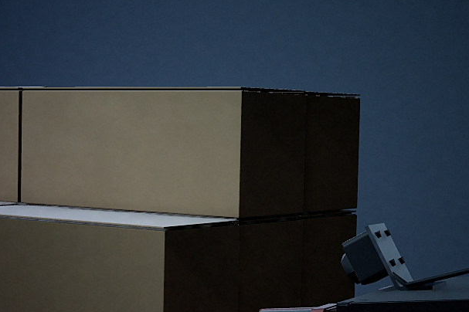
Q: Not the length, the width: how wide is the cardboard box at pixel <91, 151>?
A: 95 mm
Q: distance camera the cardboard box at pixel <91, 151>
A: 1026 mm
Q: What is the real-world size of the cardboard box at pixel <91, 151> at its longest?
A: 233 mm
